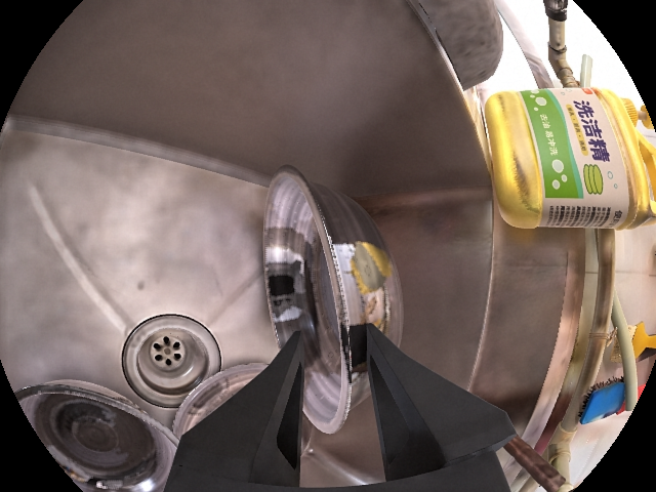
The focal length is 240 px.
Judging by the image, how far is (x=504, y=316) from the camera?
8.65 inches

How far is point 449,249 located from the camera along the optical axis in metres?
0.234

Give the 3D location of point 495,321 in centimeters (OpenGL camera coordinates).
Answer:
(20.0, -9.0, -22.7)

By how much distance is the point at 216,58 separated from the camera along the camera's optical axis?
3.26 inches

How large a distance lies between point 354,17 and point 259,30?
0.039 metres

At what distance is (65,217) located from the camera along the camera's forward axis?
113 millimetres

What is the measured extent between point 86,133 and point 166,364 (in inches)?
10.27

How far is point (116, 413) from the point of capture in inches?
5.11

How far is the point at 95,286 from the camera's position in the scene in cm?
13.9

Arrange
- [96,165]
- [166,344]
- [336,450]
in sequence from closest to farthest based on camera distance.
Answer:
1. [96,165]
2. [166,344]
3. [336,450]

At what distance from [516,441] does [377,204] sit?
0.337m

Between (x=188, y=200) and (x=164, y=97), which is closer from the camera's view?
(x=164, y=97)

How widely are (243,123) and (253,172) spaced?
100 mm

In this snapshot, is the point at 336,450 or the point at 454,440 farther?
the point at 336,450

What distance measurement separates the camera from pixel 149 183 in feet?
0.560

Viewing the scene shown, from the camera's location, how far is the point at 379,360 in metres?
0.077

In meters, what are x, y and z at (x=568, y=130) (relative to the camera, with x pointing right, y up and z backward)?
(0.218, 0.105, -0.119)
